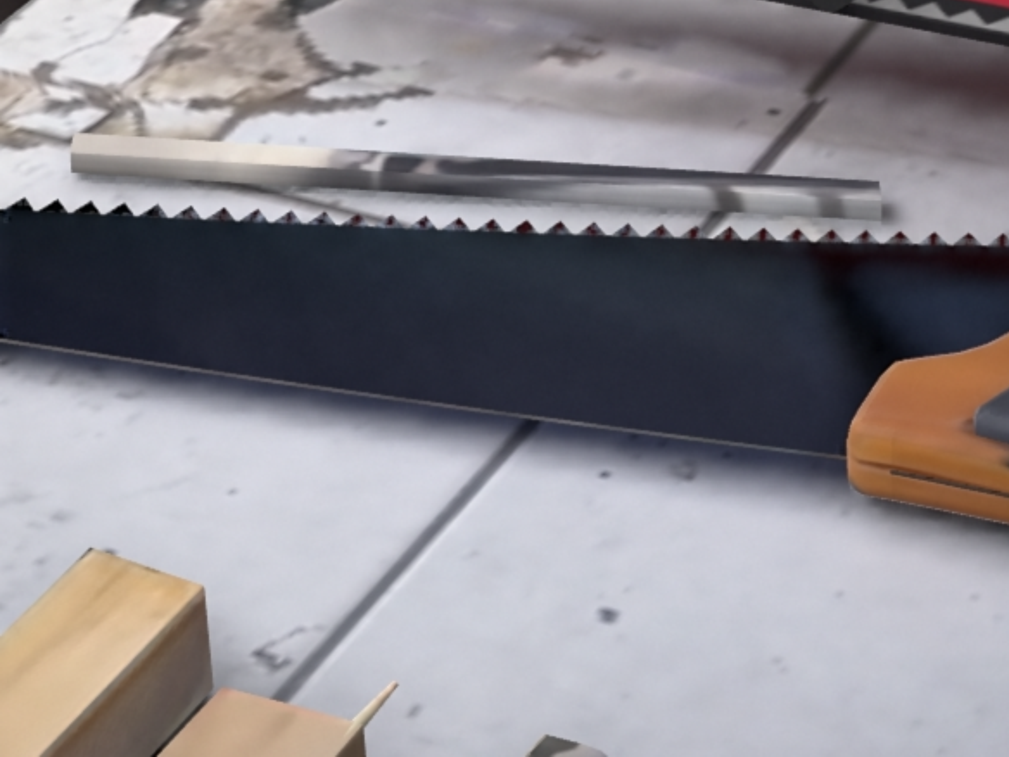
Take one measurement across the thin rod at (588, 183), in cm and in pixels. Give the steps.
True span ≈ 19.2 cm
Edge pixels: (71, 152), (880, 201)
Apparent span = √((880 − 71)² + (201 − 152)²) = 810 px
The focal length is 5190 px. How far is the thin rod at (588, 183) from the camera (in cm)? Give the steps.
Distance = focal length × true span / apparent span = 5190 × 19.2 / 810 = 123.0 cm
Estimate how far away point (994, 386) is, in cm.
111.4
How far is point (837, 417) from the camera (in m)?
1.121
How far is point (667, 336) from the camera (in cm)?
115.2
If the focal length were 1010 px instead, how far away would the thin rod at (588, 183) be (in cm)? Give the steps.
Distance = focal length × true span / apparent span = 1010 × 19.2 / 810 = 23.9 cm
